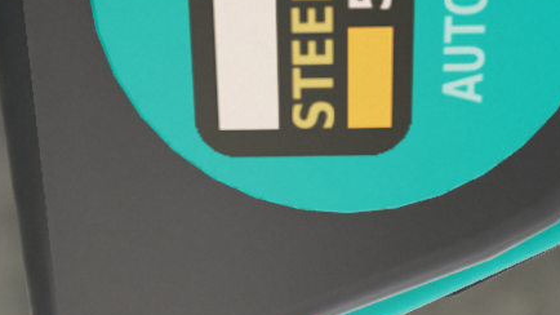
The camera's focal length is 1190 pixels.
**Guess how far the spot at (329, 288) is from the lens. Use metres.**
0.125 m.

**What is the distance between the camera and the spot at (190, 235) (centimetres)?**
12.3 cm.

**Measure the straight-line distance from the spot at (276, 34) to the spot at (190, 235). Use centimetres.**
2.4 cm.

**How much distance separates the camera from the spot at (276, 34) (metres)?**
0.113 m.

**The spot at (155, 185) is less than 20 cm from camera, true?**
Yep.

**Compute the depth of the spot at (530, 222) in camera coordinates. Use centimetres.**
12.2 cm.

